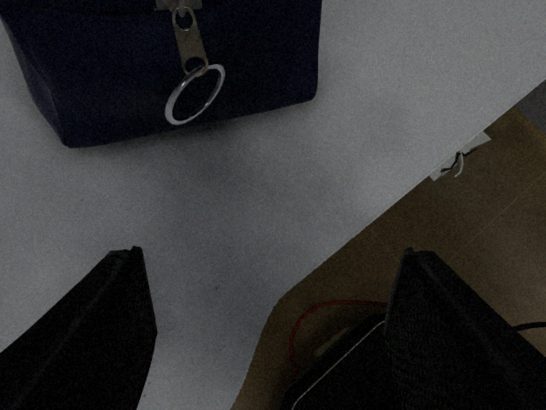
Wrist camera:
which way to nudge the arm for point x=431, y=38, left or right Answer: Right.
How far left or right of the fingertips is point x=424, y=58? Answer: Right by 9.2cm.
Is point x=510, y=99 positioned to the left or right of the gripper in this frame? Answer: Right.
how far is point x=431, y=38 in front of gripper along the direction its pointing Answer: 20.6cm.
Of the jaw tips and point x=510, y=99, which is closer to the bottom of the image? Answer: The jaw tips.
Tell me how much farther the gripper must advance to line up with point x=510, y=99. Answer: 17.7cm.
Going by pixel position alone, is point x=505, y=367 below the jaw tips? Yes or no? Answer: Yes.
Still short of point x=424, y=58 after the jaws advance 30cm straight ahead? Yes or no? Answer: No.
